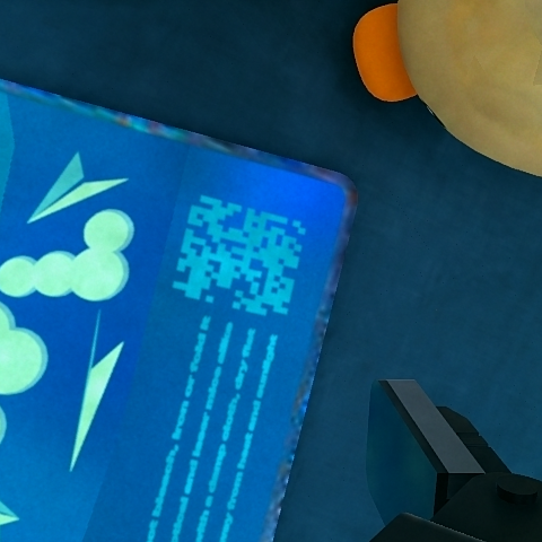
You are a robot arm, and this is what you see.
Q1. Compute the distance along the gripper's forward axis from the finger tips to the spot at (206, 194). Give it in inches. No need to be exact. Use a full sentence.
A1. To be level with the spot at (206, 194), the gripper must still advance 4 in.

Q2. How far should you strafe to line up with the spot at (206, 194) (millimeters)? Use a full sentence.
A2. I need to move sideways to line up with the spot at (206, 194), and the move is 17 mm to the right.

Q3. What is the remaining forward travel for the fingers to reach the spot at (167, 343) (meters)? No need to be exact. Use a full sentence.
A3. In the gripper's forward direction, the gap from the tips to the spot at (167, 343) measures 0.08 m.

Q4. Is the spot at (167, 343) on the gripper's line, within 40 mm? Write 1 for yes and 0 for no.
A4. 1

